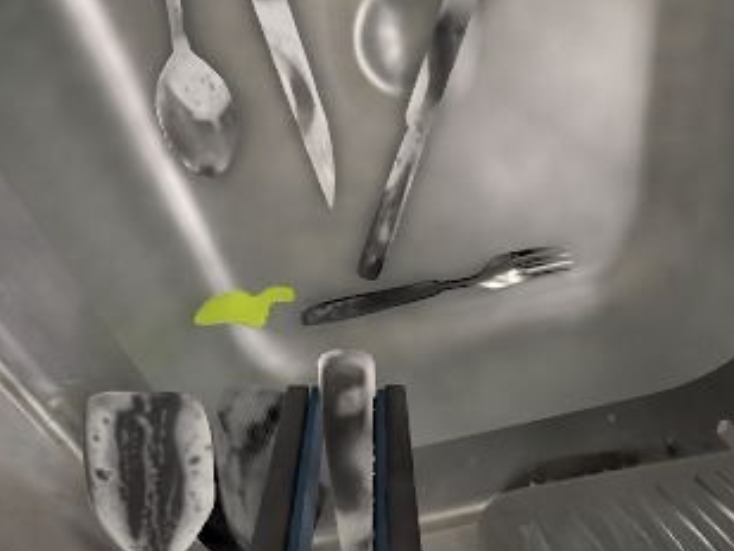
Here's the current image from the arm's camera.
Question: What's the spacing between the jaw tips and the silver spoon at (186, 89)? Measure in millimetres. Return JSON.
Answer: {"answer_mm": 204}

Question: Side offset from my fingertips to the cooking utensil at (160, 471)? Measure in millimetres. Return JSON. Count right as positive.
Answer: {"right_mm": -87}

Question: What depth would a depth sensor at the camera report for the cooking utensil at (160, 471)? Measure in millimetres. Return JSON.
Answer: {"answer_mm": 195}

